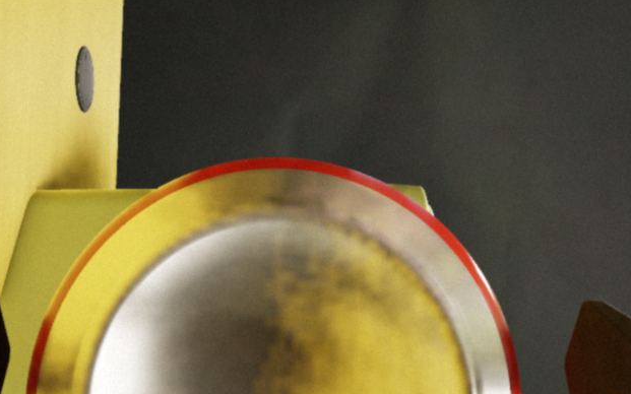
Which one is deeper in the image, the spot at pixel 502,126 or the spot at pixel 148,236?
The spot at pixel 502,126.
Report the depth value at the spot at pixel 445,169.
The camera is 122.2 cm from the spot at pixel 445,169.
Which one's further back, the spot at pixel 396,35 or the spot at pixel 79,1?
The spot at pixel 396,35 sits farther back.
